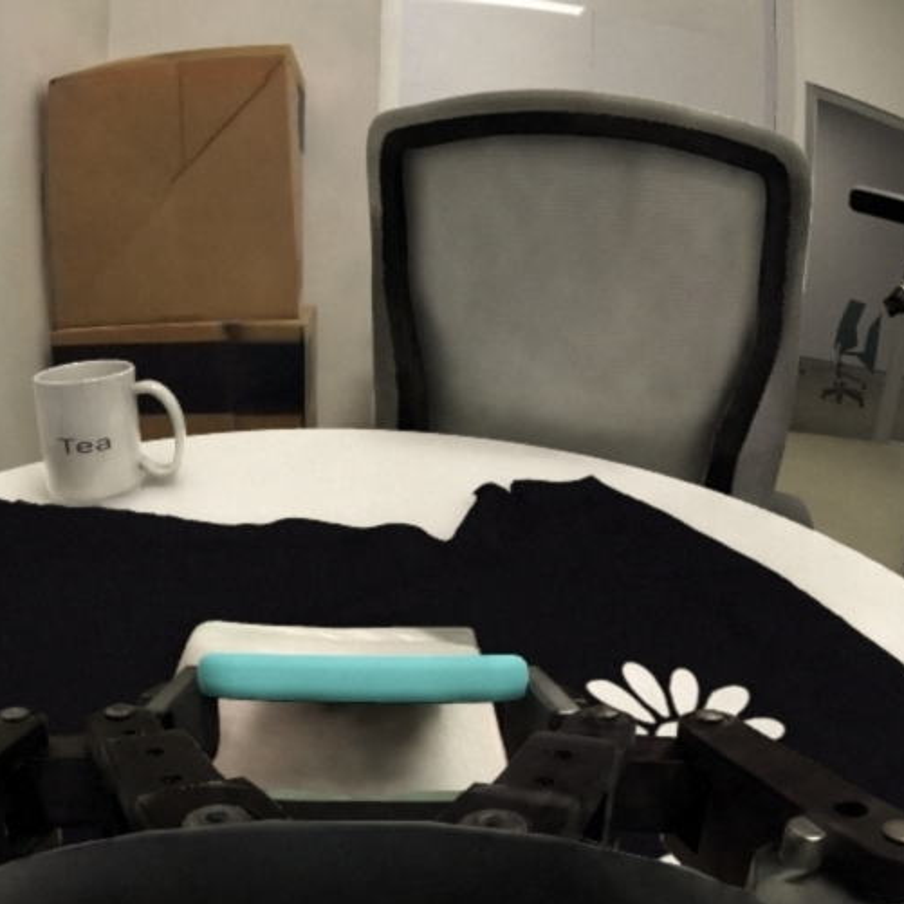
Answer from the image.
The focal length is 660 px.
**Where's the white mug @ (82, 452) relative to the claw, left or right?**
Left.

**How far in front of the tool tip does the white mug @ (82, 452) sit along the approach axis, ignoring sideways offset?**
Approx. 12.2 inches.

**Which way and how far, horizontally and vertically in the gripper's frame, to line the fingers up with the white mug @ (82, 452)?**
Left 8.3 inches; up 3.1 inches.

